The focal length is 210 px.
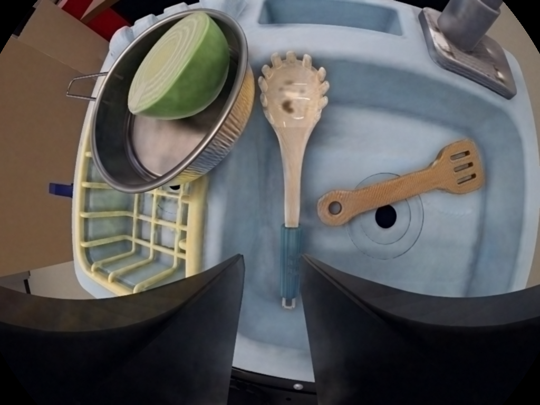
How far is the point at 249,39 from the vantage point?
103mm

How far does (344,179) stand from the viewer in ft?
0.49

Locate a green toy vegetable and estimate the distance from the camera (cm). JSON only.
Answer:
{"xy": [174, 77], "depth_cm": 5.7}

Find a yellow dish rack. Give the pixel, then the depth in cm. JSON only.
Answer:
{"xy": [189, 246], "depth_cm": 10.3}

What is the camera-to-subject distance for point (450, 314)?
0.055 feet

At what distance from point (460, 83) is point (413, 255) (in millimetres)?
130

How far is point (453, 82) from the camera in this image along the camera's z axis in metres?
0.08

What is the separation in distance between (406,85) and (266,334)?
0.18m

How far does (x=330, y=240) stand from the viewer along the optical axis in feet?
0.50

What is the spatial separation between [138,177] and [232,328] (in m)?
0.09

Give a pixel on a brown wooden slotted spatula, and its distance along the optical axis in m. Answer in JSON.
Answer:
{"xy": [370, 194], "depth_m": 0.138}

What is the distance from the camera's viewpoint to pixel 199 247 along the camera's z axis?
10.5cm

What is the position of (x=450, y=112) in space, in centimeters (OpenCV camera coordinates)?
(13.8, -6.9, 11.0)

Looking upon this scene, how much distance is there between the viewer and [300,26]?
97mm

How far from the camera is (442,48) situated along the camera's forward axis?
7.2 centimetres

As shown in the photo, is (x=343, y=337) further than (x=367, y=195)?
No

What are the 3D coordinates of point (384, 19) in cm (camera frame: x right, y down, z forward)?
(8.4, -13.5, 9.9)

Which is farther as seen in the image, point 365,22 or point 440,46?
point 365,22

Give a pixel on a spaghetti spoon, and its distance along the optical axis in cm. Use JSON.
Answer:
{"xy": [296, 106], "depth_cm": 11.7}

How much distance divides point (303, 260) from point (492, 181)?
18.0 cm

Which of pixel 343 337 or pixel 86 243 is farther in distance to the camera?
pixel 86 243
